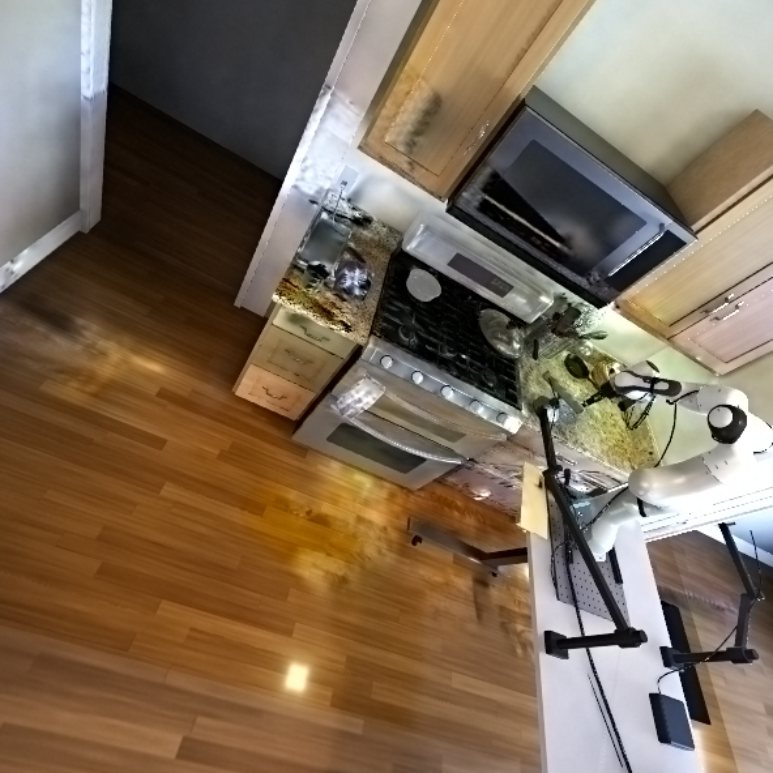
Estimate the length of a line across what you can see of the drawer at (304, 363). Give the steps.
True size ~ 33.2 cm
Edge pixels: (261, 342), (330, 376)
Size in the image = sqrt((330 - 261)**2 + (376 - 342)**2) = 77 px
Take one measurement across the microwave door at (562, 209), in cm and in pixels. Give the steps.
True size ~ 36.7 cm
Edge pixels: (530, 253), (599, 161)
Size in the image = sqrt((599 - 530)**2 + (253 - 161)**2) = 115 px
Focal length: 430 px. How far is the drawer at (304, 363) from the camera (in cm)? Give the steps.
Distance from the camera = focal length * true size / size in the image = 430 * 33.2 / 77 = 185.4 cm
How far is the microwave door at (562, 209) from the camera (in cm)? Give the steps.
Distance from the camera = focal length * true size / size in the image = 430 * 36.7 / 115 = 137.2 cm
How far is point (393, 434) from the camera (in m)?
2.003
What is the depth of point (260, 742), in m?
1.534
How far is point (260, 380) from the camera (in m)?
2.016
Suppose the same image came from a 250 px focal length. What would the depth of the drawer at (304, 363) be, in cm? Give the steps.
Distance from the camera = focal length * true size / size in the image = 250 * 33.2 / 77 = 107.8 cm
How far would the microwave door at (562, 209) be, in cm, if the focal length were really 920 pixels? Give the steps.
Distance from the camera = focal length * true size / size in the image = 920 * 36.7 / 115 = 293.6 cm
